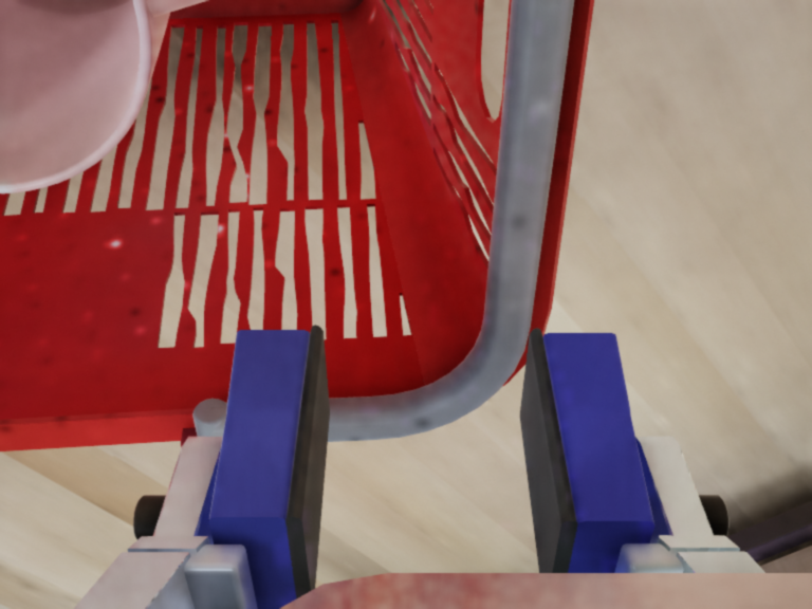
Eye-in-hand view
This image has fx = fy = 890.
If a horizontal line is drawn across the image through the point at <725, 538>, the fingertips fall above it.
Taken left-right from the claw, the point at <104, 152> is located 3 in to the left.
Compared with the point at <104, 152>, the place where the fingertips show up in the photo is lower.
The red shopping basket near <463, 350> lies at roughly 8 in from the camera.
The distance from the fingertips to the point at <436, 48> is 4 in.
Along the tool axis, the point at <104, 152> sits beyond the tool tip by 3 in.
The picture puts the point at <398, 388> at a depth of 8 in.
